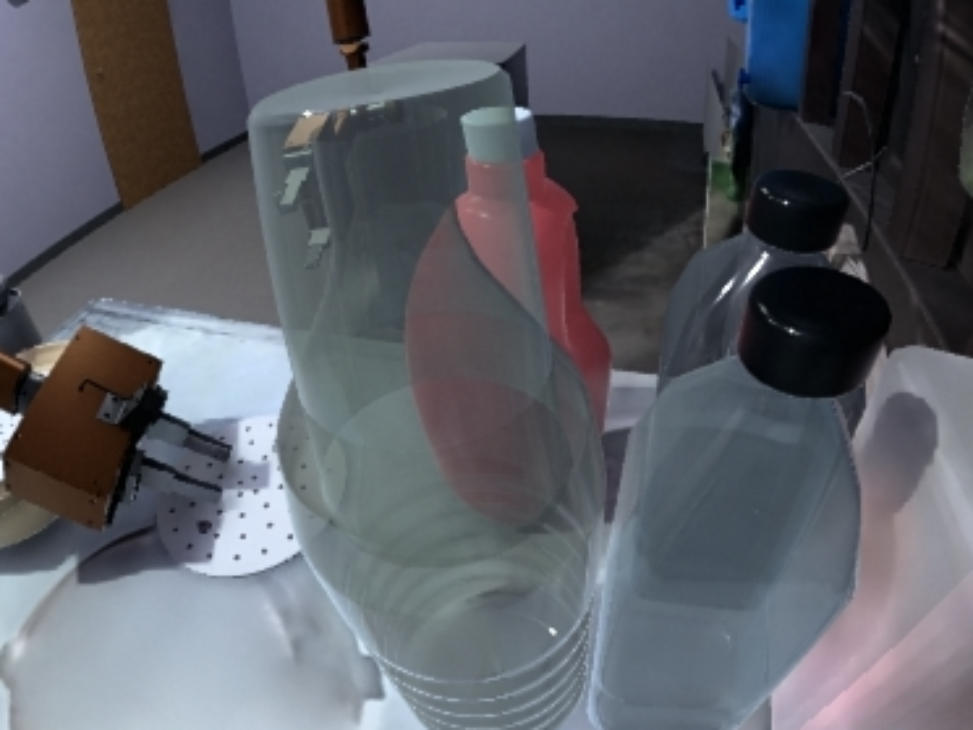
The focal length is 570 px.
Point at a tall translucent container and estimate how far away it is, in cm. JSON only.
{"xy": [375, 338], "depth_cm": 10.7}
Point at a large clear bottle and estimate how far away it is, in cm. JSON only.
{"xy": [513, 506], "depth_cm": 12.8}
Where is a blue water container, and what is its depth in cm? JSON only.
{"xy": [778, 77], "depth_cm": 79.0}
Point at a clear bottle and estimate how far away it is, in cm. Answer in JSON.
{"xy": [731, 548], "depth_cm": 13.8}
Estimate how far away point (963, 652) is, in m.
0.112
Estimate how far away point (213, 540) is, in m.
0.355
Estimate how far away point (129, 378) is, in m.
0.375
